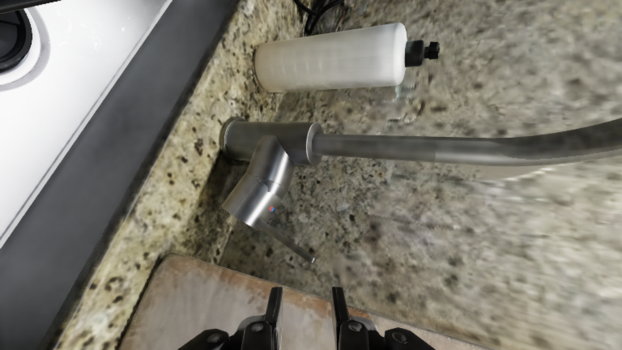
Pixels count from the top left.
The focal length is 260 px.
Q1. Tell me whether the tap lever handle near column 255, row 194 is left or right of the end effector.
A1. left

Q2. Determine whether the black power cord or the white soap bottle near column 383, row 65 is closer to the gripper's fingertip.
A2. the white soap bottle

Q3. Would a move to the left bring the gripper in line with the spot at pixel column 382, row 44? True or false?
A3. false

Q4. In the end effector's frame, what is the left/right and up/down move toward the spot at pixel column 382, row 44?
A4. right: 72 millimeters / up: 202 millimeters

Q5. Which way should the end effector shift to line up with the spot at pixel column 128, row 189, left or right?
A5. left

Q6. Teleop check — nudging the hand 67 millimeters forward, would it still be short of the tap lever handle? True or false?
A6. true

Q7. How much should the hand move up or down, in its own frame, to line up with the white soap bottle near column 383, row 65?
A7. up: 185 millimeters

